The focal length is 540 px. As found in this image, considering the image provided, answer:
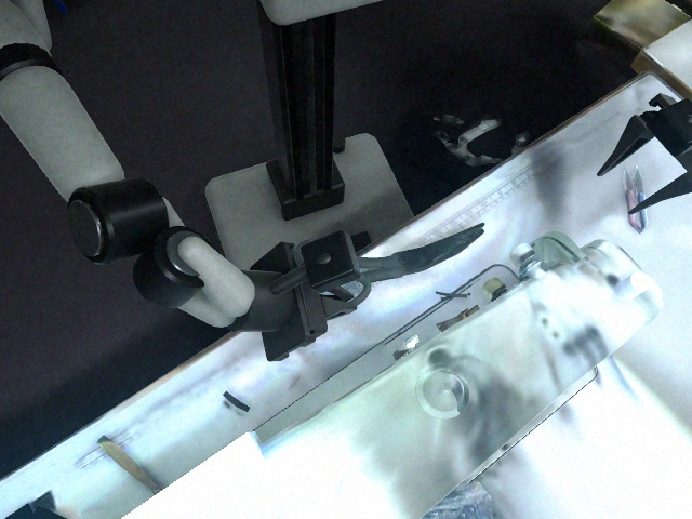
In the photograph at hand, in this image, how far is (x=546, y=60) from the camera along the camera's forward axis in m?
1.803

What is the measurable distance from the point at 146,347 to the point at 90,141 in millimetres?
1022

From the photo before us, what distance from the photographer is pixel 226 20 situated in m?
1.820

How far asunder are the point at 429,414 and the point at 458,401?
0.023 meters

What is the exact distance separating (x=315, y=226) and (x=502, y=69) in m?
0.927

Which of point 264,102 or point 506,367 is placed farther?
point 264,102

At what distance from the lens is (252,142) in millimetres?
1630

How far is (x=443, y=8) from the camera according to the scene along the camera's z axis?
73.99 inches

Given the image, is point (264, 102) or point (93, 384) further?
point (264, 102)

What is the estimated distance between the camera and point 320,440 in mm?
362

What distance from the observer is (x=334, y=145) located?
4.498 feet

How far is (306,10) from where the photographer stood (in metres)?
0.620

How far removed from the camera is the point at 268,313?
19.11 inches

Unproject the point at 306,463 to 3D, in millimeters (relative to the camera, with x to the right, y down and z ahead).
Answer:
(-26, 134, 356)

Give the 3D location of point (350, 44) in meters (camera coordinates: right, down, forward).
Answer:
(0.016, -0.712, 1.797)

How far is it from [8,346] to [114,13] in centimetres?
113.7

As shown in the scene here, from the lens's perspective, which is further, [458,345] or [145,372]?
[145,372]
